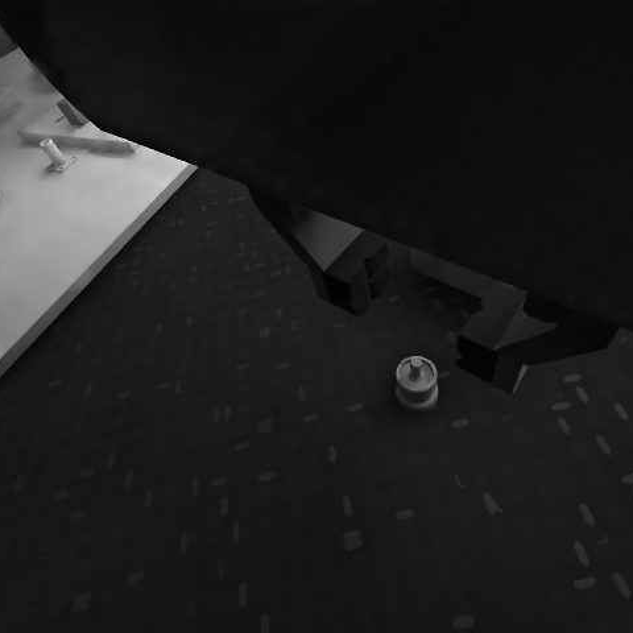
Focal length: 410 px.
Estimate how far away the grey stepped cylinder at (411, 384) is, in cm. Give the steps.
Physical size ≈ 1.3 cm
Edge pixels: (396, 384), (436, 384)
Size in pixels = 436 - 396 = 40 px
Distance = focal length * physical size / size in pixels = 410 * 1.3 / 40 = 13.3 cm
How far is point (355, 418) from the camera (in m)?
0.14
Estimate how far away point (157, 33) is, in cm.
6.5
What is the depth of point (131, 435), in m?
0.16
